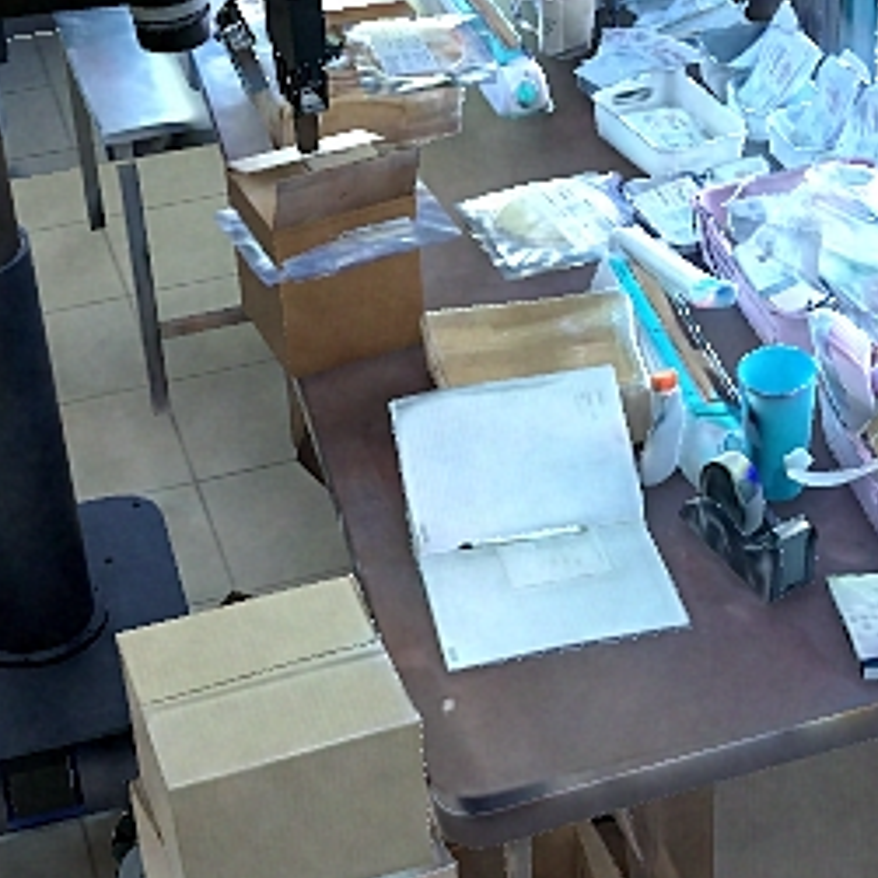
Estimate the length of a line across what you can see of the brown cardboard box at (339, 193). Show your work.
Physical span ≈ 21.4 cm
Endpoints: (241, 219), (415, 174)
Span in pixels = √((415 - 241)² + (219 - 174)²) = 180 px
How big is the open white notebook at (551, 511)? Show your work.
Physical span ≈ 24.5 cm
Endpoints: (409, 537), (639, 495)
Span in pixels = √((639 - 409)² + (537 - 495)²) = 234 px
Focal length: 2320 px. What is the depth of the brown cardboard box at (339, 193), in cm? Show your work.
Distance = focal length · physical span / span in pixels = 2320 · 21.4 / 180 = 275.8 cm
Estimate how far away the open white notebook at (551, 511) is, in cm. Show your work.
Distance = focal length · physical span / span in pixels = 2320 · 24.5 / 234 = 242.9 cm
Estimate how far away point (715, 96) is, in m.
3.215
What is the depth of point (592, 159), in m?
3.081
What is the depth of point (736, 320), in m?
2.741
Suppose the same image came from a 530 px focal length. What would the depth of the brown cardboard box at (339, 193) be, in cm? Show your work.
Distance = focal length · physical span / span in pixels = 530 · 21.4 / 180 = 63.0 cm
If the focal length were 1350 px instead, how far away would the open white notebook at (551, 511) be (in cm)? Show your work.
Distance = focal length · physical span / span in pixels = 1350 · 24.5 / 234 = 141.3 cm
